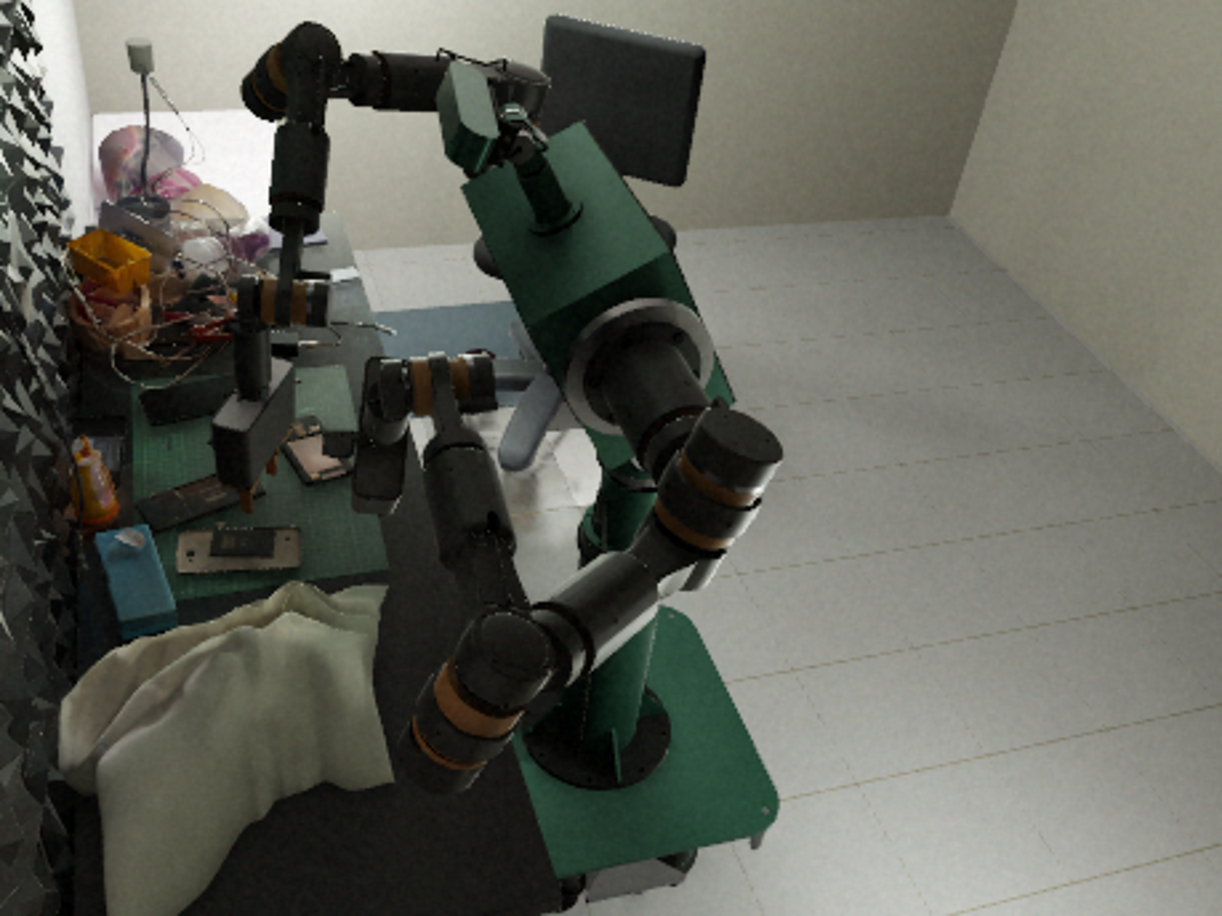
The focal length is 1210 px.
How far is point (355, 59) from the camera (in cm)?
149.7
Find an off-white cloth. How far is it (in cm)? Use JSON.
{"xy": [238, 749], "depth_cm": 119.1}
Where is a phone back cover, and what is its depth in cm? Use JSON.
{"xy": [201, 544], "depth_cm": 149.0}
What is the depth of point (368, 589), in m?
1.459
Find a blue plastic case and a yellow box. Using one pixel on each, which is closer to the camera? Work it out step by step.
Blue plastic case: at (142, 565), depth ≈ 141.6 cm
Yellow box: at (121, 272), depth ≈ 178.4 cm
Depths: 141.6 < 178.4
Closer to the camera: blue plastic case
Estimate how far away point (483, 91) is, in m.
1.276
